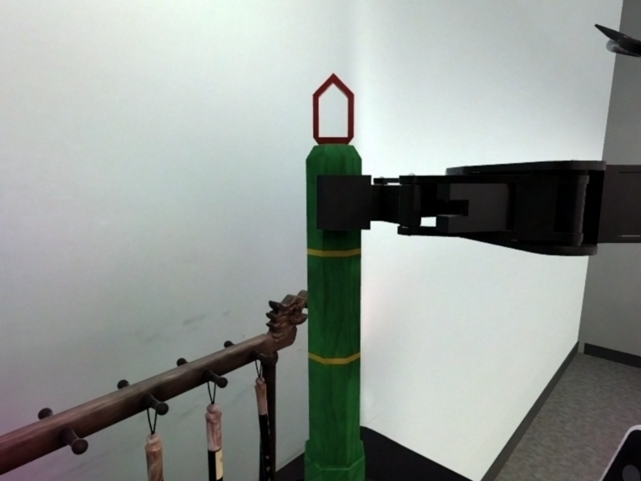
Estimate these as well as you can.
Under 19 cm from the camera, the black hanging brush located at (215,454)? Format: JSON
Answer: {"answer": false}
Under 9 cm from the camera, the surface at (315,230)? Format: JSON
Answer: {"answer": false}
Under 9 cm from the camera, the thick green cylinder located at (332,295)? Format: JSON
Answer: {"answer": false}
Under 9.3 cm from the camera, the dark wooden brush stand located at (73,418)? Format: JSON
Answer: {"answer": false}
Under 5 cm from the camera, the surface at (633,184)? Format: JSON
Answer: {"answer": false}
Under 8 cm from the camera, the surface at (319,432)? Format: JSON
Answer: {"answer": false}
